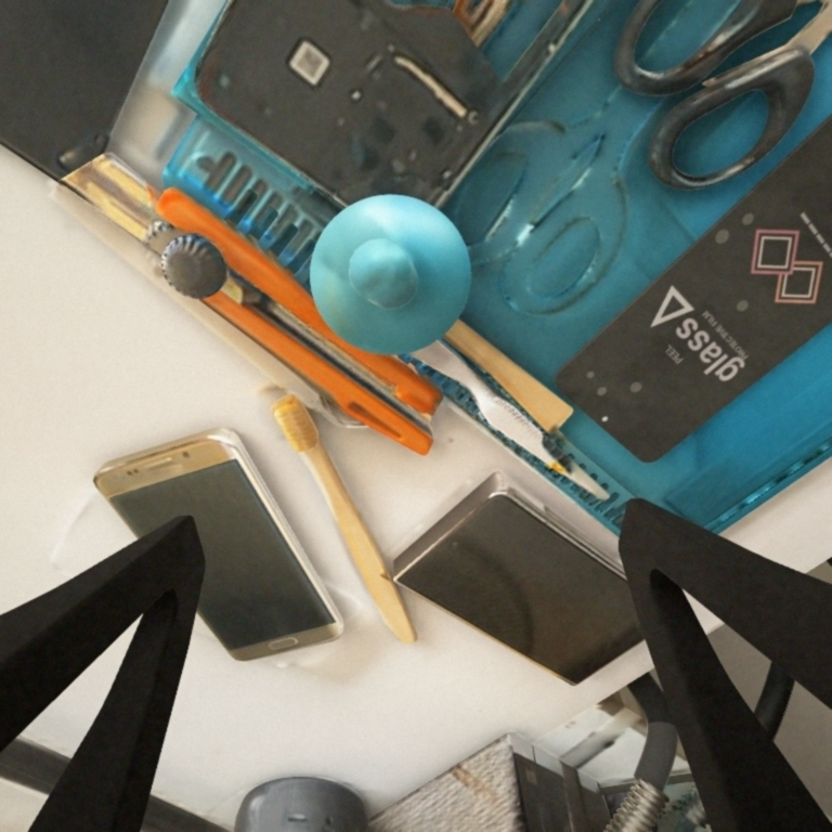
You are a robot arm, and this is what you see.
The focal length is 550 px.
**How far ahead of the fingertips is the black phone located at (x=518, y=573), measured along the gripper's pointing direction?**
0.109 meters

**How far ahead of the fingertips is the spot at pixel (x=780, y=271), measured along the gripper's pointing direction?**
0.120 meters

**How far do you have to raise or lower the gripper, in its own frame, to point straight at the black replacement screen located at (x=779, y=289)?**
up: 0.014 meters

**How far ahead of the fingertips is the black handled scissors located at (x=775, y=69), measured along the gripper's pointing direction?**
0.114 meters

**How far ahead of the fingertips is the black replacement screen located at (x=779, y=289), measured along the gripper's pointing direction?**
0.120 meters

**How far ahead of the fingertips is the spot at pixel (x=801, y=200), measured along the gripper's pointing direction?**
0.120 meters

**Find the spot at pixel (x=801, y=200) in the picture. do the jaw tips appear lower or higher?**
lower

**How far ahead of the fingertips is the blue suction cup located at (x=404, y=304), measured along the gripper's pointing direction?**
0.093 meters

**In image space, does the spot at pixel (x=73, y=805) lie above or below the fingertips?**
below

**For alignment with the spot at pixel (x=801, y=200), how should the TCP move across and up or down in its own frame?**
right: 0.147 meters, up: 0.047 meters

